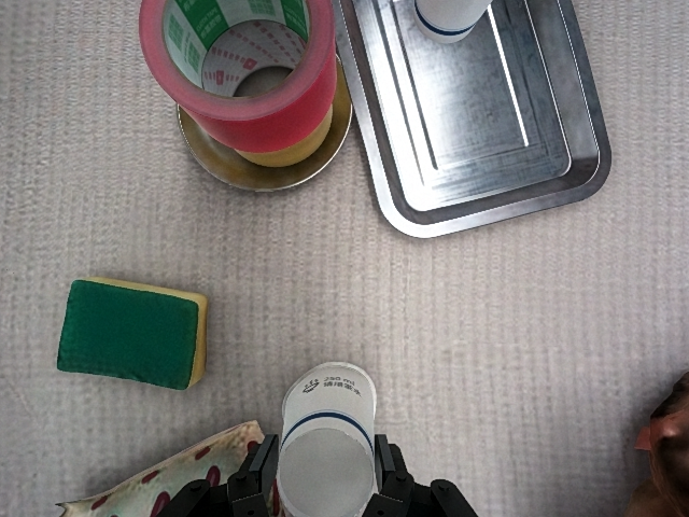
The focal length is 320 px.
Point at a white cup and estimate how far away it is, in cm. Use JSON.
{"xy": [309, 465], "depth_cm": 17.7}
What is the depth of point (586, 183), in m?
0.247
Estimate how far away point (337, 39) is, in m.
0.250
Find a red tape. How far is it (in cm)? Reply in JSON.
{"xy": [257, 123], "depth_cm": 16.7}
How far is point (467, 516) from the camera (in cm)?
12.5
